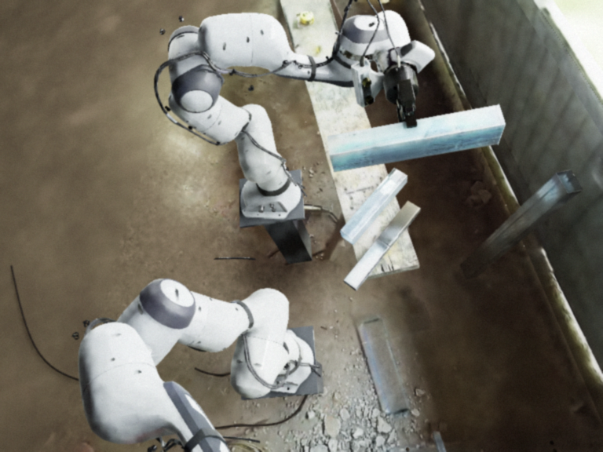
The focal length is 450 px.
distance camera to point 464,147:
0.97 metres
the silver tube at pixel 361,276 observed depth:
1.42 metres
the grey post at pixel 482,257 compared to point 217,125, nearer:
Point 217,125
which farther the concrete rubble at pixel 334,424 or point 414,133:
The concrete rubble at pixel 334,424
